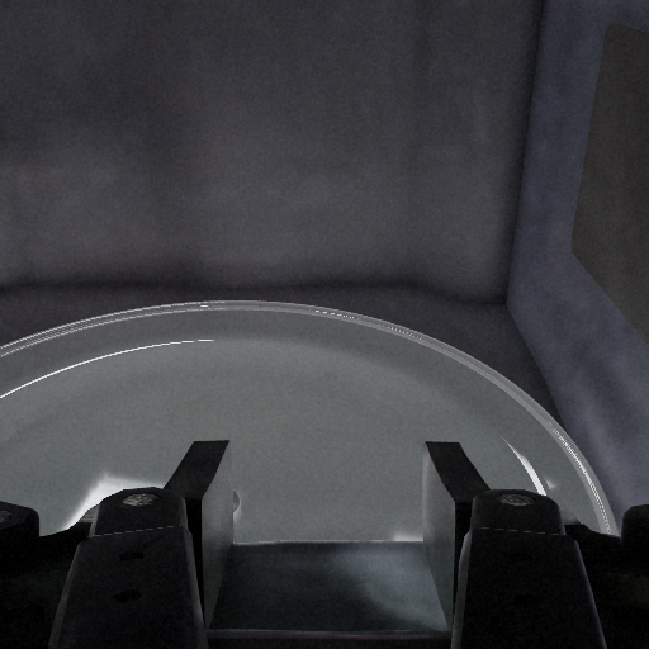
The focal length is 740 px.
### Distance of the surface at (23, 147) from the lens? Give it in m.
0.333

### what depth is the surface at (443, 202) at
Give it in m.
0.336

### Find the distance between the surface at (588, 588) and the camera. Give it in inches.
2.6

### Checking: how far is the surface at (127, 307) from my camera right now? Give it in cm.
35.4

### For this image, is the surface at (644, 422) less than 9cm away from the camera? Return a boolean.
false

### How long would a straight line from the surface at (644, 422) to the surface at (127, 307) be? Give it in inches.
9.4

